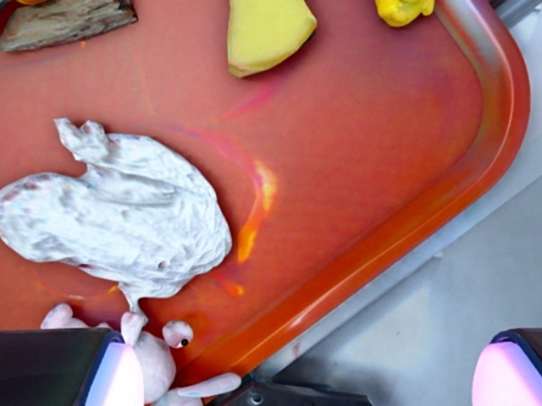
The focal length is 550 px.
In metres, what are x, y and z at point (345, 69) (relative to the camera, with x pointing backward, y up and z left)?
(-0.287, 0.069, -0.039)

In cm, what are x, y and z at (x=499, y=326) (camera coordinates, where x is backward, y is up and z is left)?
(-32.7, -7.3, -13.4)

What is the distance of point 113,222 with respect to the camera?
10.88 inches

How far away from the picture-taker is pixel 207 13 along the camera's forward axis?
0.921ft

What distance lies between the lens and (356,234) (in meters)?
0.303

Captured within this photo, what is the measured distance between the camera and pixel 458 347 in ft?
1.080

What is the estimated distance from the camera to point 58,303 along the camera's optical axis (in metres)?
0.306

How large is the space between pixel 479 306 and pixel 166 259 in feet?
0.601

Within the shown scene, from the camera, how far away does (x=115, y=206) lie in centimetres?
27.7

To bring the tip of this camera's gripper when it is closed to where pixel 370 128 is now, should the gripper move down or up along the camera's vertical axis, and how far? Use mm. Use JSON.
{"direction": "up", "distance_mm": 67}

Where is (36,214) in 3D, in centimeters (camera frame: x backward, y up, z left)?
(-27.8, -0.6, 11.8)

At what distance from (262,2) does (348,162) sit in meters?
0.093

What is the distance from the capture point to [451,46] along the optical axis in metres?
0.287

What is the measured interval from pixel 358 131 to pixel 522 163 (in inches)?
3.71

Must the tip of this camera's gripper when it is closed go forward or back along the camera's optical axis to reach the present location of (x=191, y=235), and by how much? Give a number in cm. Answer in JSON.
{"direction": "forward", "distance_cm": 18.1}

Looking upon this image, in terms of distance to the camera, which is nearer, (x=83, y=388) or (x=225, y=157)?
(x=83, y=388)

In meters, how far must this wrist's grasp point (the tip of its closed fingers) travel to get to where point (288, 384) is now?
0.247

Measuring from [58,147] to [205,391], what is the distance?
0.148 metres

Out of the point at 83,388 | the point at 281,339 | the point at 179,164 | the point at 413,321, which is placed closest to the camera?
the point at 83,388

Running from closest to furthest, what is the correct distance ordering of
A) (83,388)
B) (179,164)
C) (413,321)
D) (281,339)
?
(83,388), (179,164), (281,339), (413,321)

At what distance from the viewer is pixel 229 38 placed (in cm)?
26.0

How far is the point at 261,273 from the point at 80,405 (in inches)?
9.42

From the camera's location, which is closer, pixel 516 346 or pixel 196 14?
pixel 516 346

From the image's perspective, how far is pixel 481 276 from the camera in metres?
0.322

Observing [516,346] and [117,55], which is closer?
[516,346]

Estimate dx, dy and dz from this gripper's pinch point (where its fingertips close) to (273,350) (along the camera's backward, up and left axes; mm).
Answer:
(-202, -52, 5)

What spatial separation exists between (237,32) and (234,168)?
0.234 feet
